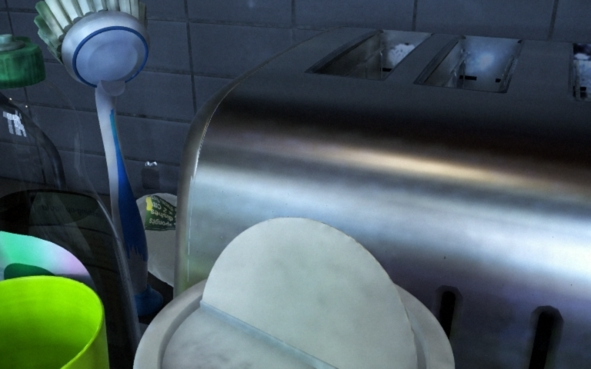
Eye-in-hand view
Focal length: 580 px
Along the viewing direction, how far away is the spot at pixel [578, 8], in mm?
Approx. 410 millimetres
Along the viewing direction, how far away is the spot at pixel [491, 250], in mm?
Approx. 211 millimetres
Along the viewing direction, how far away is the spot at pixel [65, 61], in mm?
Approx. 312 millimetres
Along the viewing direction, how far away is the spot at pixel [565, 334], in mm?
Approx. 205 millimetres
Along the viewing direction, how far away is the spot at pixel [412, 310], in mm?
Approx. 155 millimetres
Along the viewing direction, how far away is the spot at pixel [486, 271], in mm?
Approx. 212 millimetres
